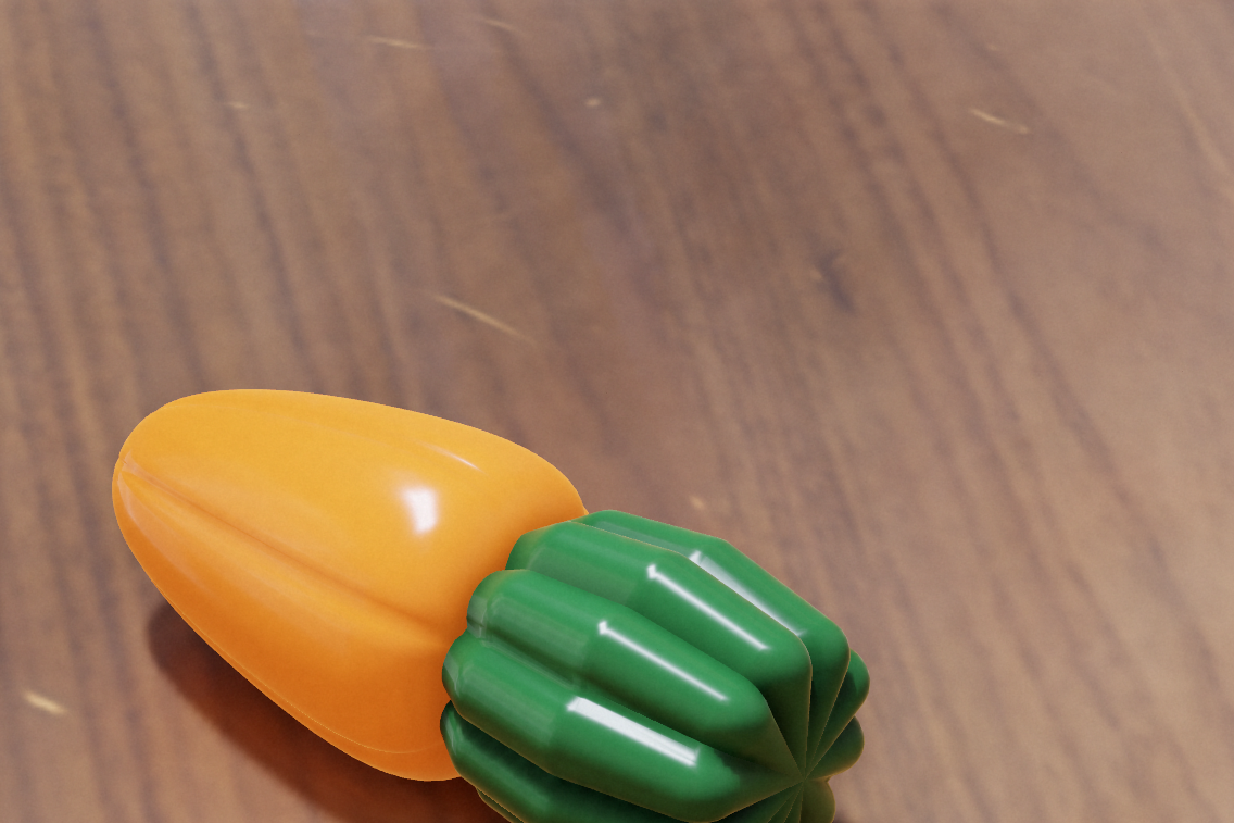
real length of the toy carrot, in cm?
9.2 cm
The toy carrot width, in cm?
3.8 cm
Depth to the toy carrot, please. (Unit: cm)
56.3 cm
